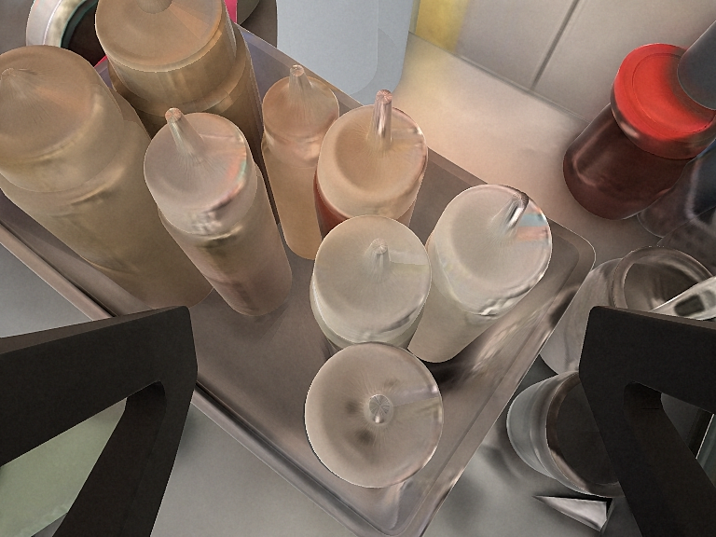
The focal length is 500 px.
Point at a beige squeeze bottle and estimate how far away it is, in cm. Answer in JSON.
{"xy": [209, 163], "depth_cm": 19.8}
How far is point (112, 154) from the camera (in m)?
0.201
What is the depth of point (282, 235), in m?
0.363
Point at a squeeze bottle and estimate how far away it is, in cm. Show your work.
Location: (377, 436)
Endpoints: (323, 364), (425, 466)
Size in the image = √((425 − 323)² + (466 − 364)²) = 144 px
Physical size ≈ 4.8 cm
Depth = focal length × physical size ÷ size in the image = 500 × 4.8 ÷ 144 = 16.7 cm
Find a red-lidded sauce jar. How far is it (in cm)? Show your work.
Location: (625, 177)
Endpoints: (580, 134), (659, 197)
Size in the image = √((659 − 580)² + (197 − 134)²) = 101 px
Physical size ≈ 7.2 cm
Depth = focal length × physical size ÷ size in the image = 500 × 7.2 ÷ 101 = 35.6 cm
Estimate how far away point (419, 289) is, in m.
0.190
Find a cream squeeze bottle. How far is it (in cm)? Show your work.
Location: (502, 259)
Endpoints: (430, 234), (508, 312)
Size in the image = √((508 − 430)² + (312 − 234)²) = 110 px
Physical size ≈ 4.5 cm
Depth = focal length × physical size ÷ size in the image = 500 × 4.5 ÷ 110 = 20.5 cm
